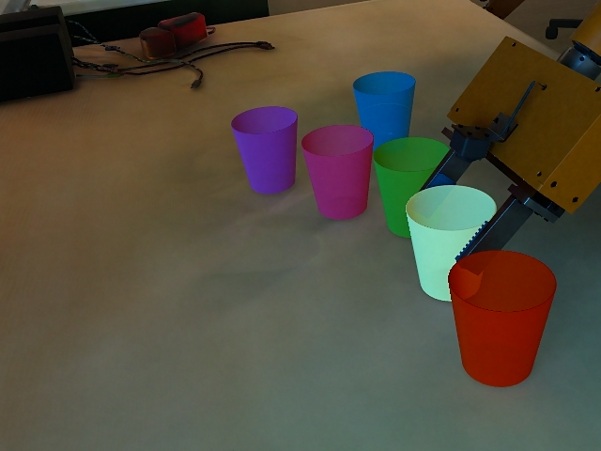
For this image, determine the depth of the pink cup at (340, 191). In cm, please. A rough figure will do. Write numbers in words. seventy-five centimetres
Give your best guess for how wide the pink cup at (340, 191) is. In cm, please. A rough figure will do. Write numbers in words. six centimetres
Can you tell me which is farther away, the red cup at (503, 281) or the dark charging cable at (195, 83)? the dark charging cable
gripper aperture needed for the red cup at (503, 281) (cm)? A rough figure will do. Write numbers in words. seven centimetres
